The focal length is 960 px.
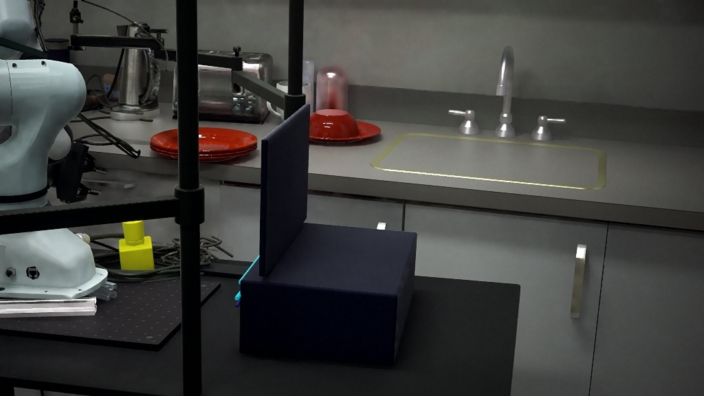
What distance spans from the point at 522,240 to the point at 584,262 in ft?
0.47

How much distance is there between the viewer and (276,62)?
2.87 m

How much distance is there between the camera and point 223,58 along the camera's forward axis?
217.6 cm

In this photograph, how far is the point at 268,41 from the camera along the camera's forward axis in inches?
112.68

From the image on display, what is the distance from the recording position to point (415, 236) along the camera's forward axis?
1775 millimetres

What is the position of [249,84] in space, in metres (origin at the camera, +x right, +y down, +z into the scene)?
(-0.219, -0.244, 2.060)

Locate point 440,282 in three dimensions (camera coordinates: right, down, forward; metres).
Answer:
(0.172, 0.165, 1.873)

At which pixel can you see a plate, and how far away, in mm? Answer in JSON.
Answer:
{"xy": [375, 130], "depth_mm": 2595}

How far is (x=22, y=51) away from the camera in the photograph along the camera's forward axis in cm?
165.0

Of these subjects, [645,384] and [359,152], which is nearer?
[645,384]

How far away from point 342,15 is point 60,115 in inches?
51.27

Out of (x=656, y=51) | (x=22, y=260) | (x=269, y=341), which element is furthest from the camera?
(x=656, y=51)

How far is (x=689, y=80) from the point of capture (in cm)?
258.5

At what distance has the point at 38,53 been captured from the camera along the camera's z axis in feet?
5.50

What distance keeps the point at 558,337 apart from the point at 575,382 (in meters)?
0.12

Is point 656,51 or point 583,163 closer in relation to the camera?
point 583,163

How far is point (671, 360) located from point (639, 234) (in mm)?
300

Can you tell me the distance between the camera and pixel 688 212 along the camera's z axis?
2.02 m

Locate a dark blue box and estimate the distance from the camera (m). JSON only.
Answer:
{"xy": [321, 314], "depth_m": 1.506}

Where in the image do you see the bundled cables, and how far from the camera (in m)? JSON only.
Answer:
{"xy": [178, 267], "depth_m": 1.852}
